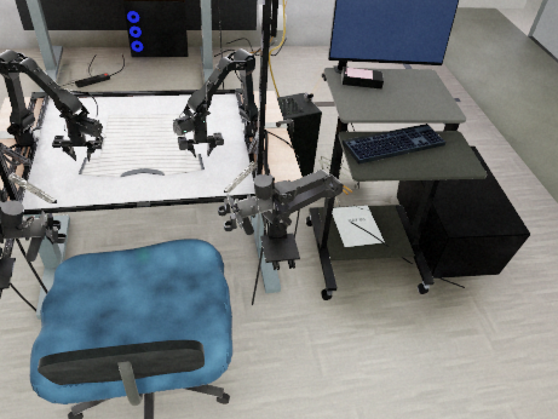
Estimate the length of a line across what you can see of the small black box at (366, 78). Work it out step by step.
Physical size ~ 19.6 cm
Edges: (341, 75), (383, 80)
Apparent size = sqrt((383 - 341)**2 + (80 - 75)**2) = 42 px
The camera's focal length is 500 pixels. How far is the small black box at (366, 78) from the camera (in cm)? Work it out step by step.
Depth = focal length * physical size / apparent size = 500 * 19.6 / 42 = 233.3 cm
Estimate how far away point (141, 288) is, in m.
1.88
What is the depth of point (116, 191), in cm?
190.9
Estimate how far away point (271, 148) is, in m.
2.21
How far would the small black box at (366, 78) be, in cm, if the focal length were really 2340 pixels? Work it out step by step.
Depth = focal length * physical size / apparent size = 2340 * 19.6 / 42 = 1092.0 cm
